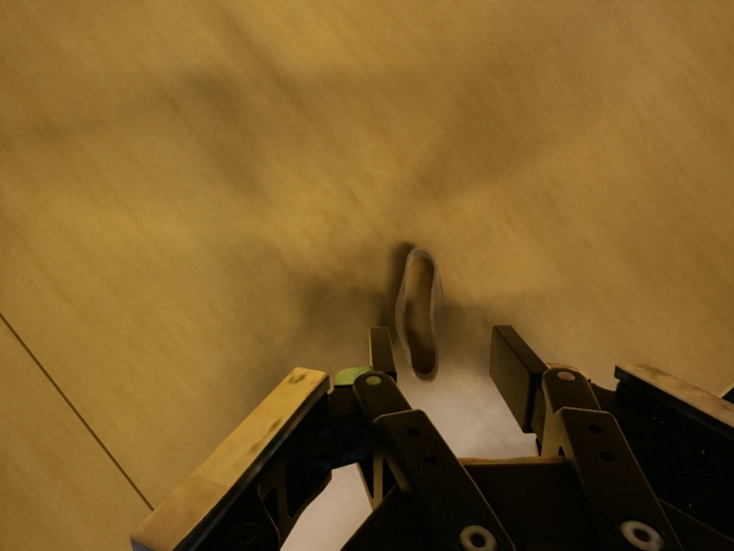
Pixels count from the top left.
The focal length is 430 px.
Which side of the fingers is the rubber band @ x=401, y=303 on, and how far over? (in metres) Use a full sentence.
Measured sideways from the fingers, the position of the rubber band @ x=401, y=303 is 0.015 metres to the left.
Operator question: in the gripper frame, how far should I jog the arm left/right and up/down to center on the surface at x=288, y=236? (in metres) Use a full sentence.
The alignment correction needed for the surface at x=288, y=236 in the gripper's own frame is 0.062 metres to the left and 0.039 metres up.
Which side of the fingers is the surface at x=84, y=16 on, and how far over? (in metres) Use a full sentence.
Measured sideways from the fingers, the position of the surface at x=84, y=16 is 0.150 metres to the left.
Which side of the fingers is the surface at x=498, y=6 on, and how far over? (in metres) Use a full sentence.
Measured sideways from the fingers, the position of the surface at x=498, y=6 is 0.031 metres to the right.
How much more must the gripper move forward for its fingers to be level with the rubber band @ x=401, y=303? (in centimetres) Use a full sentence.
In the pointing direction, the distance still to close between the jaws and the rubber band @ x=401, y=303 is 0.9 centimetres.
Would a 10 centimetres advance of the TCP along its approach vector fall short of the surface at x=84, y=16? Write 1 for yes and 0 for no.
0
